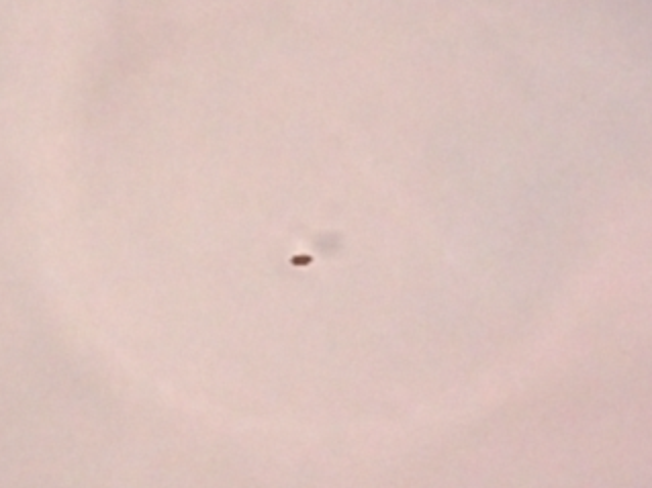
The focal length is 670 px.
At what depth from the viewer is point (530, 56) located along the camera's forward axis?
0.17 metres

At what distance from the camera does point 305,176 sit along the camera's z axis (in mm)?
150

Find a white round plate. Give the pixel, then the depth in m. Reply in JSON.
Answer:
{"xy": [287, 105], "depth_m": 0.156}

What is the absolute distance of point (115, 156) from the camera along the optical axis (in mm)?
143

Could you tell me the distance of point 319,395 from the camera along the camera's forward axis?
0.429 ft

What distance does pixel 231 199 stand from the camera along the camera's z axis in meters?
0.14

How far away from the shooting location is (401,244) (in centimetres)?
14.7
